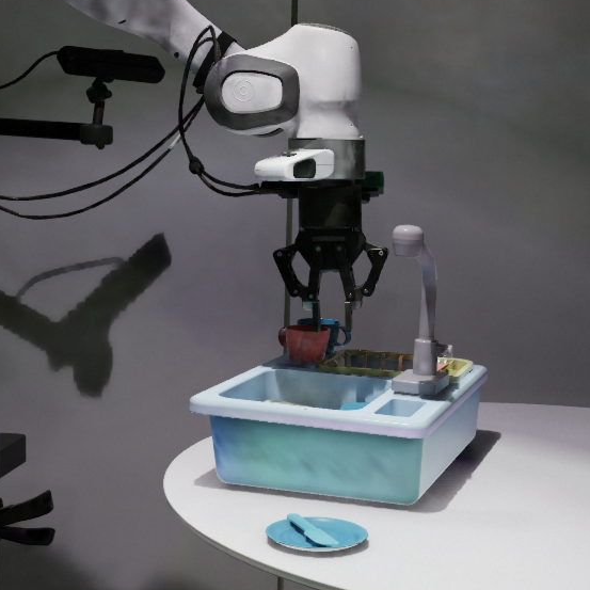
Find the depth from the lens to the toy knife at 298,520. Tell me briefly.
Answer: I'd say 4 ft.
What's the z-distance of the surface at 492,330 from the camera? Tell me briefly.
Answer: Looks like 7 ft.
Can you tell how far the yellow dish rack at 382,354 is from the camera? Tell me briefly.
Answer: The yellow dish rack at 382,354 sits about 6 ft away.
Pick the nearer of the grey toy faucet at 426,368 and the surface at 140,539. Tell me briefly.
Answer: Going with the grey toy faucet at 426,368.
